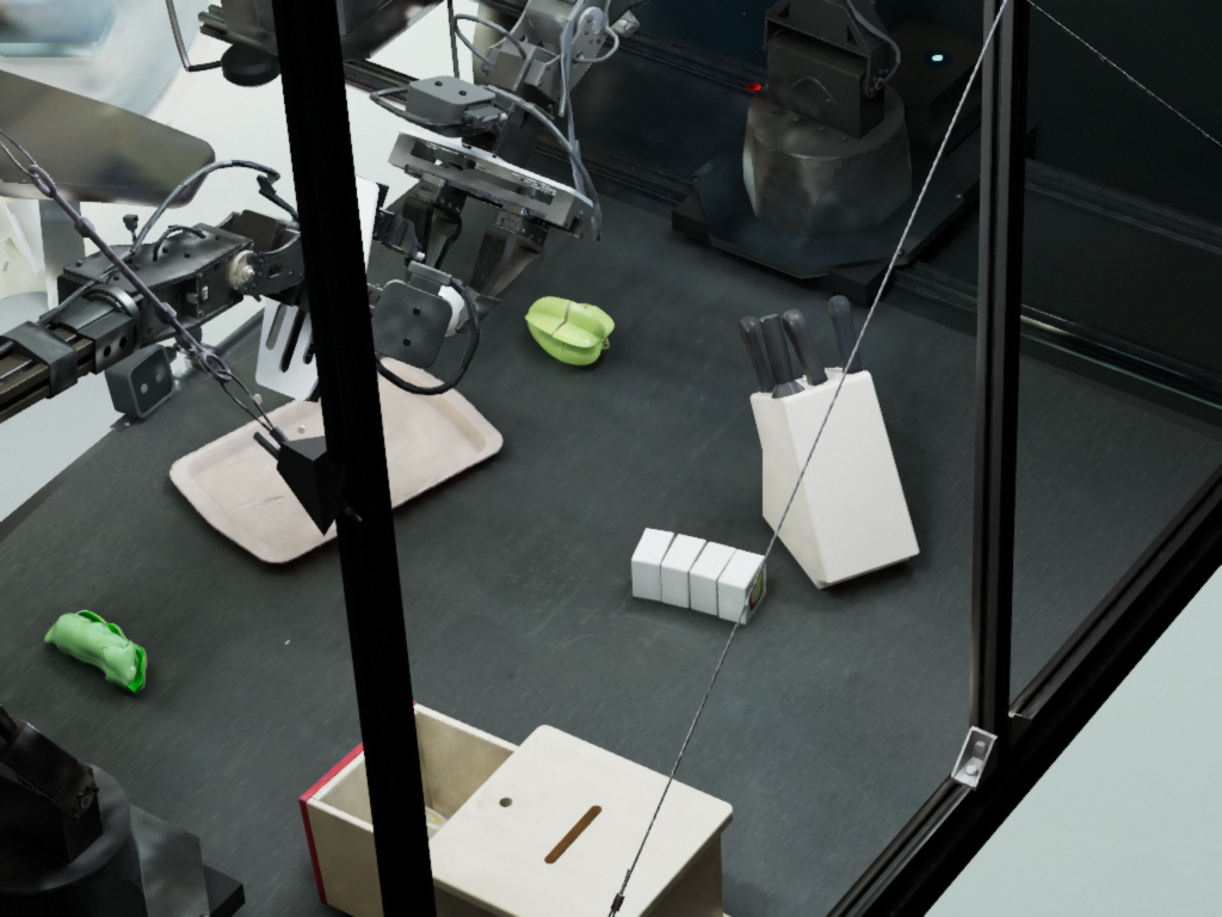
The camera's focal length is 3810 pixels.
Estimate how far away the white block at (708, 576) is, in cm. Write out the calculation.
Physical span ≈ 5.0 cm
Opposite edges: (699, 611), (718, 543)
Span in the image = √((718 − 699)² + (611 − 543)²) = 71 px
Depth = focal length × physical span ÷ span in the image = 3810 × 5.0 ÷ 71 = 268.3 cm
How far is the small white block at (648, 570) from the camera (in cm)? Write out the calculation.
Physical span ≈ 4.9 cm
Opposite edges: (643, 598), (656, 530)
Span in the image = √((656 − 643)² + (598 − 530)²) = 69 px
Depth = focal length × physical span ÷ span in the image = 3810 × 4.9 ÷ 69 = 270.6 cm
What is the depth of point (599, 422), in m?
2.88
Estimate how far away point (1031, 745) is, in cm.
258.9
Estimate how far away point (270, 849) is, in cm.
254.4
